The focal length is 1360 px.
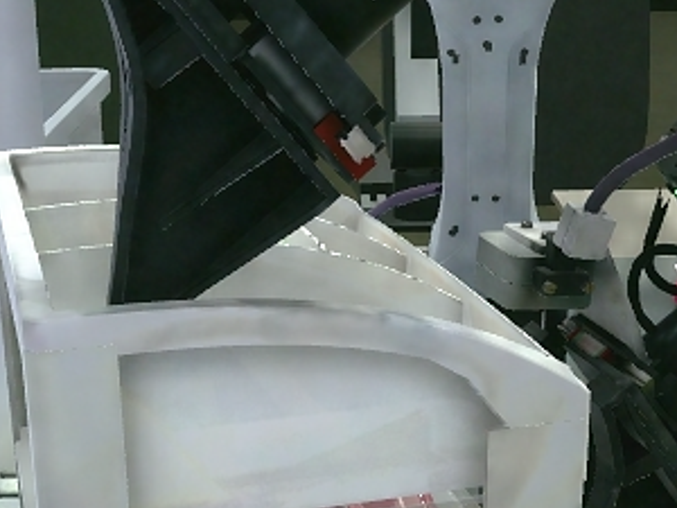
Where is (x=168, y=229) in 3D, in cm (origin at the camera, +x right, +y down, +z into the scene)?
(-5.1, -0.7, 40.4)

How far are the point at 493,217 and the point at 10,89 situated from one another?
39.2cm

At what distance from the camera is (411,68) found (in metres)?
1.473

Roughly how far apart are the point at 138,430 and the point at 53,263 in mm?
92

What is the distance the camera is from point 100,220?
1.691 ft

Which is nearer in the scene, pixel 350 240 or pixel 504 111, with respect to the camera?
pixel 350 240

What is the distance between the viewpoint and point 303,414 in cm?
39.5

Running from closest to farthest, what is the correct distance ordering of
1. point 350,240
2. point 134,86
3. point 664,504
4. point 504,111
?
1. point 134,86
2. point 350,240
3. point 664,504
4. point 504,111

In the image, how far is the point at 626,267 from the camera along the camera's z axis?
4.295 ft

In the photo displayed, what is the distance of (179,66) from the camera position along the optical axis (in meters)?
0.372

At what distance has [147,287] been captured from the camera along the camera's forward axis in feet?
1.341

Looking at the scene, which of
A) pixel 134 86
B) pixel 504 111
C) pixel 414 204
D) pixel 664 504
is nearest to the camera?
pixel 134 86

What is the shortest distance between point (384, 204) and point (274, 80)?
0.456 metres

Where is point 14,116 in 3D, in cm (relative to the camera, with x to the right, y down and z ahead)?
(-22.9, -9.8, 96.0)

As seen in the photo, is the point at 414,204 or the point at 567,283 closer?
the point at 567,283

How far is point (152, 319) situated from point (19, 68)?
25.85 inches

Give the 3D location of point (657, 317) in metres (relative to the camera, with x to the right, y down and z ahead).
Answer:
(0.272, 0.054, 1.165)

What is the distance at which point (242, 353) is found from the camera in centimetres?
38.4

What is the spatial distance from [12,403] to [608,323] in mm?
261

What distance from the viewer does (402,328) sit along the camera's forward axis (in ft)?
1.268

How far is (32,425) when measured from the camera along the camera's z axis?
0.365 m

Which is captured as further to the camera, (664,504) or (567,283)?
(664,504)

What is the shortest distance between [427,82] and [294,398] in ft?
3.620
